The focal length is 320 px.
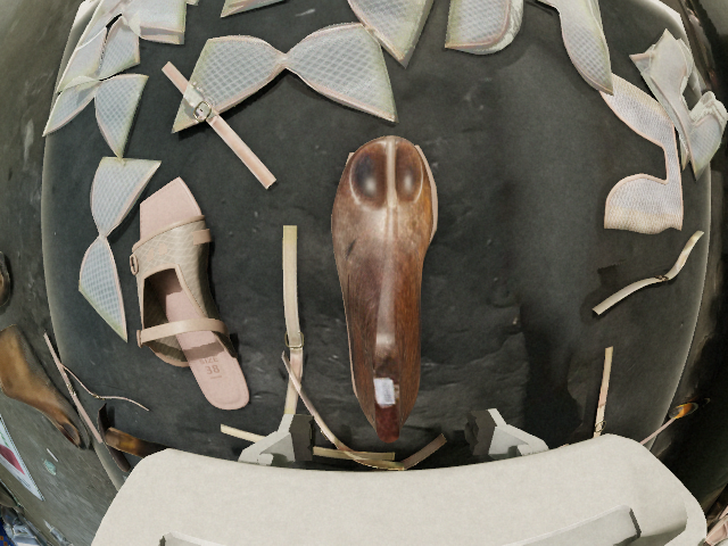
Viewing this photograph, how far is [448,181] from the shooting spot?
0.890 feet

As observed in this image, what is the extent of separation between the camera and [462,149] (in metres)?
0.27

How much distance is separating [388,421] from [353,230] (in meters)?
0.15

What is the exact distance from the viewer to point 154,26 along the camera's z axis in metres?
0.23

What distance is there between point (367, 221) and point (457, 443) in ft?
0.91

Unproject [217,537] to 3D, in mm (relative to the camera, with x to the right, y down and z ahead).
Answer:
(-41, 74, 60)

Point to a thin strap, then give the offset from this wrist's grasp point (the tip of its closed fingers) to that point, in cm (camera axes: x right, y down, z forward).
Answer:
(289, 367), offset (-8.7, 1.6, 14.6)

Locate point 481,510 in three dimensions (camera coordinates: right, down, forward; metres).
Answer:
(0.036, 0.072, 0.072)

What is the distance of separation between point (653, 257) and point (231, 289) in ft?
1.63

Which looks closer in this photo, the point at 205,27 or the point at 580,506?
the point at 580,506

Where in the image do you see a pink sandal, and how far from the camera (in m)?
(196, 336), 0.292 m

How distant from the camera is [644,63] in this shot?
22.9 cm

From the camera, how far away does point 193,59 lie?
0.25 metres

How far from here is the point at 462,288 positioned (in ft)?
0.95

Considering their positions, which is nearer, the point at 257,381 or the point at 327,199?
the point at 327,199

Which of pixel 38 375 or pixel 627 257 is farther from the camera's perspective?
pixel 38 375

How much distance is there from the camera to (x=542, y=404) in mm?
315

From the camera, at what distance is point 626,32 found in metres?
0.22

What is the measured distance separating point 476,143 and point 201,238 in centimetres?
26.8
